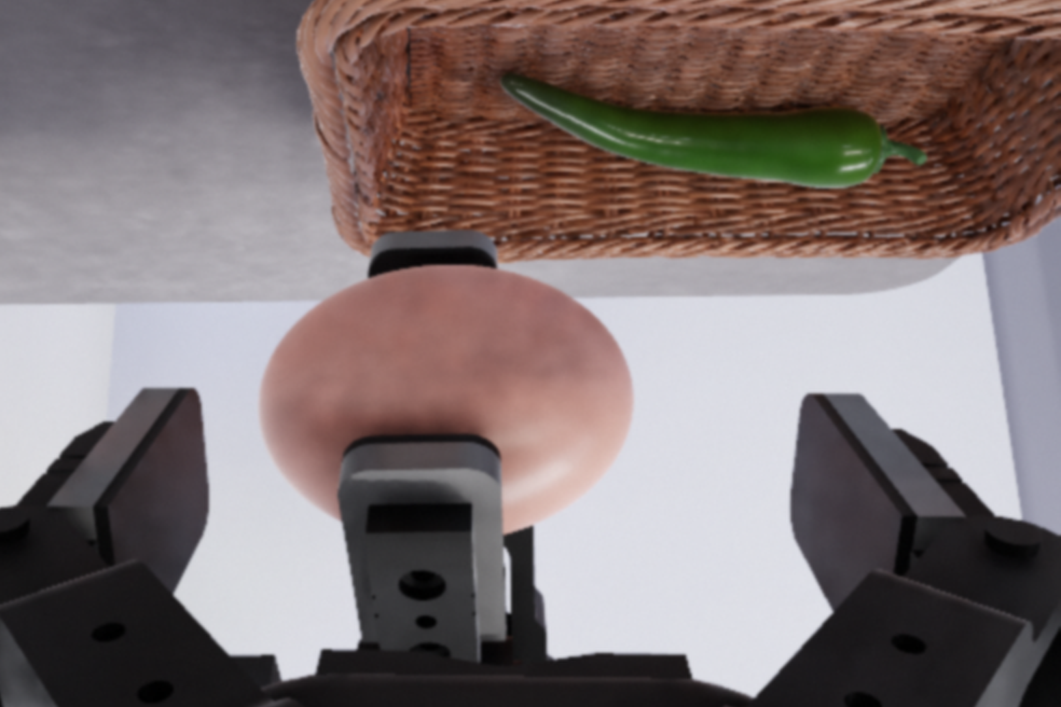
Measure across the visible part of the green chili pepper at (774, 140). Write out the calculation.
Actual size ≈ 15.5 cm
Endpoints: (544, 118), (926, 156)
Size in the image = sqrt((926 - 544)^2 + (156 - 118)^2) = 384 px
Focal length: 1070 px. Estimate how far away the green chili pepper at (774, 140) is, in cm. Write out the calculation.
Distance from the camera = focal length * actual size / size in the image = 1070 * 15.5 / 384 = 43.2 cm
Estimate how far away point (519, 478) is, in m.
0.152
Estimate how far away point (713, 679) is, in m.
1.330
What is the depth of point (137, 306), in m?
1.459
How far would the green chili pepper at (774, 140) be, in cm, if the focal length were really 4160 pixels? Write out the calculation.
Distance from the camera = focal length * actual size / size in the image = 4160 * 15.5 / 384 = 167.9 cm
